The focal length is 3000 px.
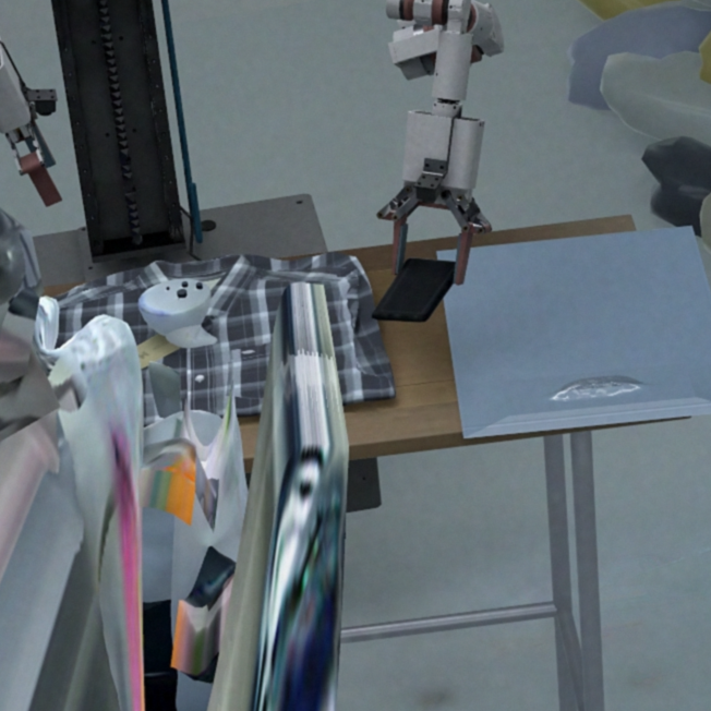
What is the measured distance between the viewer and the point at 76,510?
245.6 centimetres

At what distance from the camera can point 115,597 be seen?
7.922 ft

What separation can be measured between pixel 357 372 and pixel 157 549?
2.261 feet

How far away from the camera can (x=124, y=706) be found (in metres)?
2.30

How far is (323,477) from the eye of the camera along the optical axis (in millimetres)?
2593

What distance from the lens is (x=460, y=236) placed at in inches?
138.00

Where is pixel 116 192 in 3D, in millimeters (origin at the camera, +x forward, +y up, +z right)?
(4406, 239, -351)

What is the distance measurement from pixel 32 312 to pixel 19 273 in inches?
1.40

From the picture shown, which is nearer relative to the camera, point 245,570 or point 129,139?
point 245,570

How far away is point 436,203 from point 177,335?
35.1 centimetres

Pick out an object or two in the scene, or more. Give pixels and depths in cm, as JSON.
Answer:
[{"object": "black phone", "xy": [412, 288], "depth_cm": 349.8}]

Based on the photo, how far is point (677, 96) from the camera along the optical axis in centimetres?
527.0

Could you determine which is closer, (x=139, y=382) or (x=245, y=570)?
(x=245, y=570)

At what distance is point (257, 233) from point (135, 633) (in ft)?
7.01

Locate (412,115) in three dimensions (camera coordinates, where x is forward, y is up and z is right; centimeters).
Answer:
(349.5, 28.0, 6.7)

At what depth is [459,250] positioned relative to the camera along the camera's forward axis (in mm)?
3507

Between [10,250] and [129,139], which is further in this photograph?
[129,139]

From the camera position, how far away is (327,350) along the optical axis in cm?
274.0
